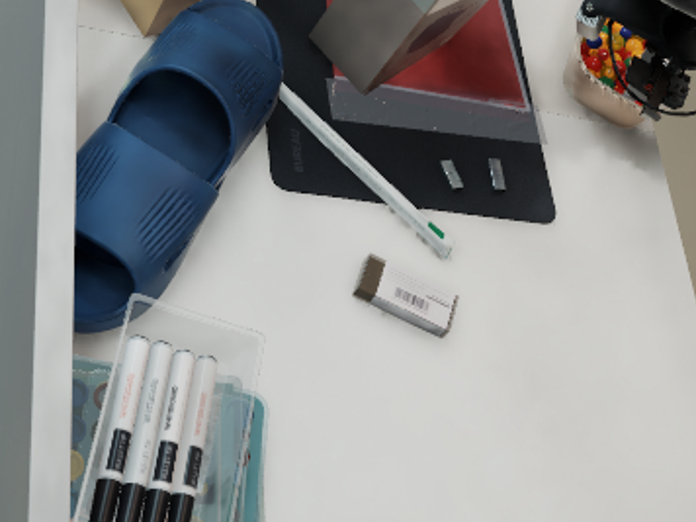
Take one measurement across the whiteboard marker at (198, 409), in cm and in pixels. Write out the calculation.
Physical span ≈ 10.2 cm
Endpoints: (183, 492), (208, 355)
Span in pixels = √((208 - 183)² + (492 - 355)²) = 139 px
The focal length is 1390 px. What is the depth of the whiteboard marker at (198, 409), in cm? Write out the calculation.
Depth = focal length · physical span / span in pixels = 1390 · 10.2 / 139 = 102.0 cm
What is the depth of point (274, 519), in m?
1.043
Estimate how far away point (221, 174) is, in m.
1.112
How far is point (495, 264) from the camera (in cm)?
127.9
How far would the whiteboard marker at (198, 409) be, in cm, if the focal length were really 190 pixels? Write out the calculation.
Depth = focal length · physical span / span in pixels = 190 · 10.2 / 139 = 13.9 cm
